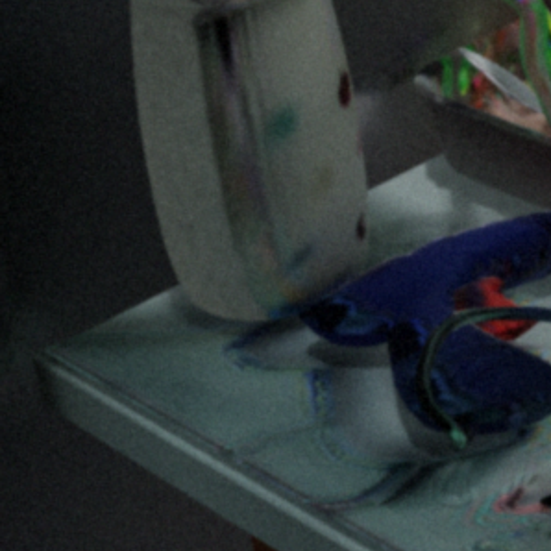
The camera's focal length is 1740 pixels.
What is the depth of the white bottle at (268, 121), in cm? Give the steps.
Actual size ~ 8.0 cm
Endpoints: (142, 142), (356, 108)
Apparent size = sqrt((356 - 142)**2 + (142 - 108)**2) = 217 px
Distance = focal length * actual size / apparent size = 1740 * 8.0 / 217 = 64.1 cm
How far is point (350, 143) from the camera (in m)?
0.651
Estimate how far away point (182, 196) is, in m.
0.639
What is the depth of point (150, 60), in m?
0.619
